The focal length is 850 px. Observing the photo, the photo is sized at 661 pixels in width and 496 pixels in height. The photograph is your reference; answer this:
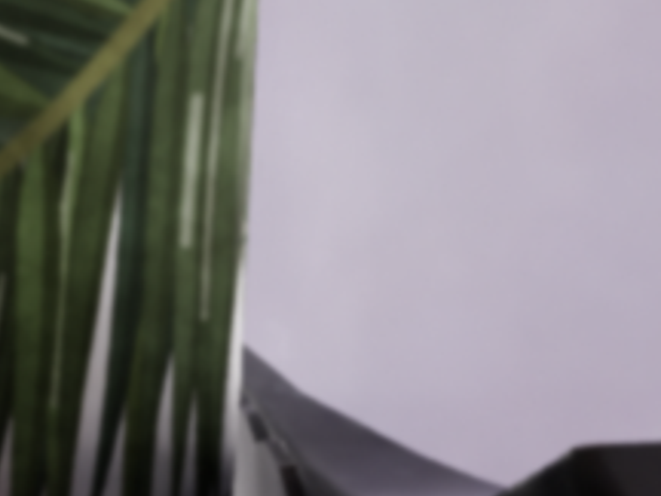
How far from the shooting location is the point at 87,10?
0.220 feet

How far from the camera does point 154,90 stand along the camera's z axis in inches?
2.84

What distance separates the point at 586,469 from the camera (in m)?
0.039

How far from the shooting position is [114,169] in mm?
74

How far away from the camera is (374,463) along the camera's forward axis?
0.285 ft

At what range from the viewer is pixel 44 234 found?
0.076 m

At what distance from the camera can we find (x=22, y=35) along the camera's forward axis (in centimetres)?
6.6
